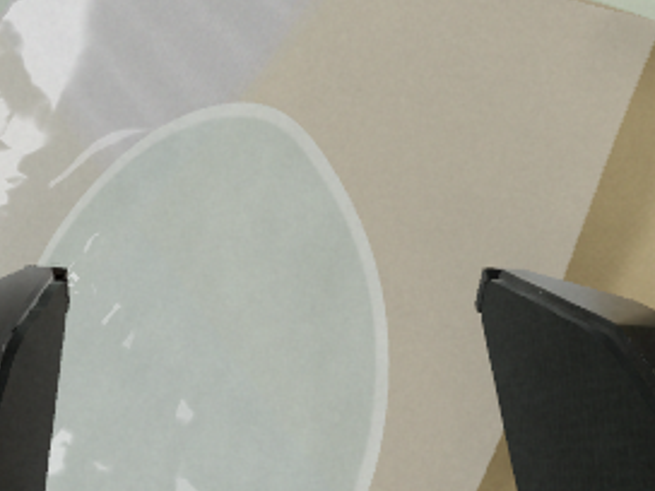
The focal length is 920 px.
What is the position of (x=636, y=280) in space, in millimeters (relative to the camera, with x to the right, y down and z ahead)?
(50, 6, 162)

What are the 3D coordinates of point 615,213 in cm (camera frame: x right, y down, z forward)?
(4.8, -0.6, 16.5)

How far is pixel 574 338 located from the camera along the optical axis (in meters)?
0.09

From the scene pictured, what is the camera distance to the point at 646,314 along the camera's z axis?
0.09 meters

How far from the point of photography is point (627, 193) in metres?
0.17

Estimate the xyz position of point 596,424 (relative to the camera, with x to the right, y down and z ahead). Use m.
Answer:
(0.022, 0.015, 0.081)

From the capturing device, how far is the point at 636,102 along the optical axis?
0.17 meters

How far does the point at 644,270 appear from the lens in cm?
16.1

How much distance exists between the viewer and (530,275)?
0.345 ft

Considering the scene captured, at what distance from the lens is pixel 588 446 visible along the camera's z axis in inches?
3.26

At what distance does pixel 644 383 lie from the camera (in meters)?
0.08

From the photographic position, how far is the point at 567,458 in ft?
0.28
